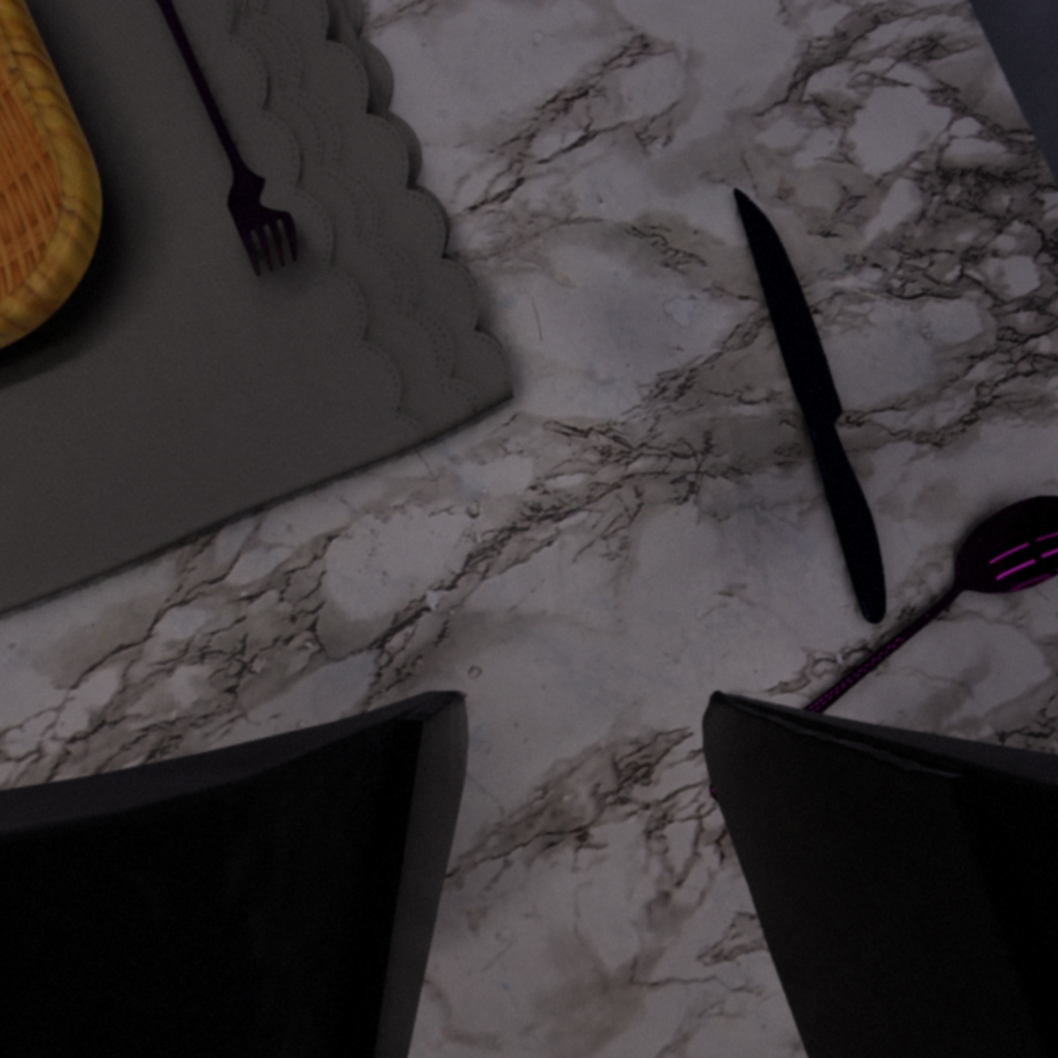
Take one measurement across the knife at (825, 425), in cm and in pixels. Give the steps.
Real size ≈ 20.6 cm
Endpoints: (758, 205), (884, 617)
Size in pixels = √((884 - 758)² + (617 - 205)²) = 431 px
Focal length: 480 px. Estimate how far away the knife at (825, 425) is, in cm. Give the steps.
Depth = focal length · real size / size in pixels = 480 · 20.6 / 431 = 22.9 cm
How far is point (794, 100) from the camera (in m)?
0.24
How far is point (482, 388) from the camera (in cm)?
20.9
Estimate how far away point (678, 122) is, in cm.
23.7
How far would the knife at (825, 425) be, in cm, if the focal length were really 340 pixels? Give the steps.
Depth = focal length · real size / size in pixels = 340 · 20.6 / 431 = 16.3 cm
